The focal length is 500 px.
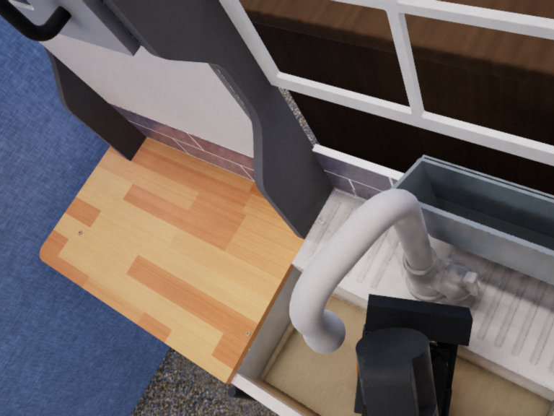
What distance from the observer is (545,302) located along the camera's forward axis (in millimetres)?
502

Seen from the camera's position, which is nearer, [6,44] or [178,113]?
[178,113]

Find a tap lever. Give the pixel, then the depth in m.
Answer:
[459,289], 0.487 m

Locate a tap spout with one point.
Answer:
(348, 237)

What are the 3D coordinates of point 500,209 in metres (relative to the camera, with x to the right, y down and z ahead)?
(0.200, 0.001, 0.440)

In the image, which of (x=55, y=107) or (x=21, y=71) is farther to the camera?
(x=55, y=107)

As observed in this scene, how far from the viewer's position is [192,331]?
0.644 meters

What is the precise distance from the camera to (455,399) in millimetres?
582

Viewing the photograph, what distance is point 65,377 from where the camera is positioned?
982 mm

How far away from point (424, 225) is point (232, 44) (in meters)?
0.216

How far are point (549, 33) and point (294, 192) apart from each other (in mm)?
358

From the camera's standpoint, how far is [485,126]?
606 millimetres

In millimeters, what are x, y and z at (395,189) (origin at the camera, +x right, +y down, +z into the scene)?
(88, -14, 369)

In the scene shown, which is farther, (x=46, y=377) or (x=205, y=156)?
(x=46, y=377)

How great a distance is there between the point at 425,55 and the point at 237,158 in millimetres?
257

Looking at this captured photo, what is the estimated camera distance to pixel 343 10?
57.0 centimetres

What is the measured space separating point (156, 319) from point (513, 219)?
1.499 ft

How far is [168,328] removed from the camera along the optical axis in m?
0.659

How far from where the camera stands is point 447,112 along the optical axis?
62.3 centimetres
